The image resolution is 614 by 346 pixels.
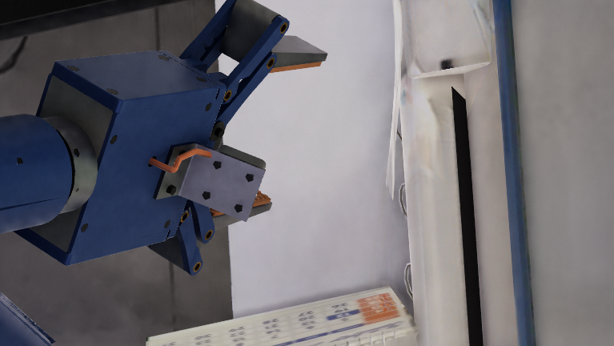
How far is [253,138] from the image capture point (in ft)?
4.793

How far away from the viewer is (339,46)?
4.810 ft

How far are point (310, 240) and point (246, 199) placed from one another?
1.992 feet

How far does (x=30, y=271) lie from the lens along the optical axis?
7.515ft

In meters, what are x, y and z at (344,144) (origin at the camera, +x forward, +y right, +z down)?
(1.460, 0.030, -0.022)

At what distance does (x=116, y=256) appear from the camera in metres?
2.292

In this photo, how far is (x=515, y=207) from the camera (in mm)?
1191

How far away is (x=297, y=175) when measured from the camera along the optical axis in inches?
57.43

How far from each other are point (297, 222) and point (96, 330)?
881mm

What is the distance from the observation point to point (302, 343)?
4.381 feet

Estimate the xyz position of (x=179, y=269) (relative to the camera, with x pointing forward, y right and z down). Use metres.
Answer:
(2.291, -0.158, 0.120)

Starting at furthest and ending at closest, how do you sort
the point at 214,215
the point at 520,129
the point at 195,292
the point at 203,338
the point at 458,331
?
the point at 195,292, the point at 203,338, the point at 458,331, the point at 520,129, the point at 214,215

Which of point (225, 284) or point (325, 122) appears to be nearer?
point (325, 122)

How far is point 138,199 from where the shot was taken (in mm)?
833

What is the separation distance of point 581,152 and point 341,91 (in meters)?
0.406

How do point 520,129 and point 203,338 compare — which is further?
point 203,338

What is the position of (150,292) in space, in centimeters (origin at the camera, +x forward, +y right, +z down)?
(228.9, -19.5, 14.8)

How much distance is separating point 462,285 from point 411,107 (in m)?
0.130

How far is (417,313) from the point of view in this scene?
4.277 ft

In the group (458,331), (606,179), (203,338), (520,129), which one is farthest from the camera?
(203,338)

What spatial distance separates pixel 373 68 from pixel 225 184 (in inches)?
24.71

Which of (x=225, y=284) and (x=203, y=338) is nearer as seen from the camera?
(x=203, y=338)

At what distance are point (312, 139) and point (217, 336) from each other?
0.176m
